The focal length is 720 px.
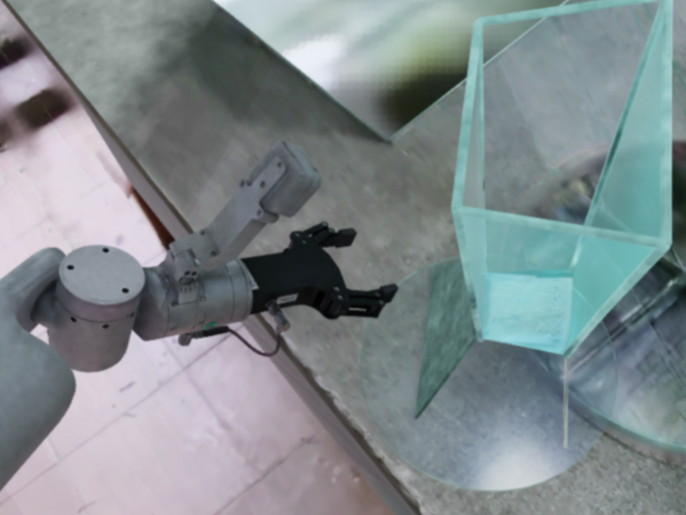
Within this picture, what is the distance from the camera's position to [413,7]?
937 millimetres

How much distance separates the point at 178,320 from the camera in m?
0.553

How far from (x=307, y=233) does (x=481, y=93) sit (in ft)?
0.877

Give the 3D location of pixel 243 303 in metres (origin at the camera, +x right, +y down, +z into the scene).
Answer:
(-0.081, 0.037, 0.584)

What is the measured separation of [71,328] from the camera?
511 mm

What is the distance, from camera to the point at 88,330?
20.05 inches

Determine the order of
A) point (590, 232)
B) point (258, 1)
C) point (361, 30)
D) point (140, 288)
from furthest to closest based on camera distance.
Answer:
point (258, 1)
point (361, 30)
point (140, 288)
point (590, 232)

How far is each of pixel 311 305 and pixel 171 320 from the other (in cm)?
13.9

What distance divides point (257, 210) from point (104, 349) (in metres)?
0.151

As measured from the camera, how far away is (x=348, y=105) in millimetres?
859

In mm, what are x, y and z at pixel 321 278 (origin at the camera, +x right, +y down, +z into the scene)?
(-19, 19, 638)

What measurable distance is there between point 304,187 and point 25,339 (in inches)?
8.30

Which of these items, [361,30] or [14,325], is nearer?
[14,325]

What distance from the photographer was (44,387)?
45.1 centimetres

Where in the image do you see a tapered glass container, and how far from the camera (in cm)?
[556, 132], 48.6 cm

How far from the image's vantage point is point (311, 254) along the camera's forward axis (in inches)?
25.89

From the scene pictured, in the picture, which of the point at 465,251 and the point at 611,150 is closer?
the point at 465,251

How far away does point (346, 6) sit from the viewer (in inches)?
37.66
